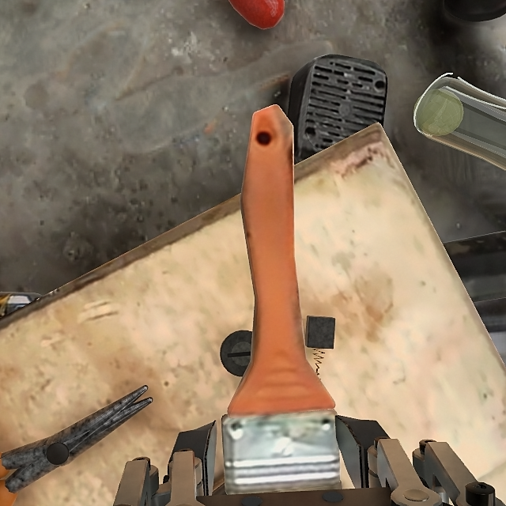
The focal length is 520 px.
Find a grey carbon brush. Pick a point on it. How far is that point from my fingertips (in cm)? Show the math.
Where the fingertips would meet: pixel (274, 423), depth ≈ 22.6 cm
Grey carbon brush: pixel (323, 337), depth ≈ 27.0 cm
Forward = object depth - fingertip depth = 27.0 - 22.6 = 4.4 cm
Right of the fingertips ≈ 2.7 cm
Down from the fingertips ≈ -3.0 cm
Total distance = √(forward² + right² + down²) = √(4.4² + 2.7² + (-3.0)²) = 6.0 cm
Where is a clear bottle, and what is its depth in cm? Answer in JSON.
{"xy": [464, 103], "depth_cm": 40.5}
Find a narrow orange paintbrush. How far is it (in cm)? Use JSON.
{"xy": [264, 417], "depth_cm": 21.7}
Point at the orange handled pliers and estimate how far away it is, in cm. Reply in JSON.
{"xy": [38, 457], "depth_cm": 25.0}
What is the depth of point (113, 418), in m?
0.257
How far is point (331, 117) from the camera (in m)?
0.421
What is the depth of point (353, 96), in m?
0.423
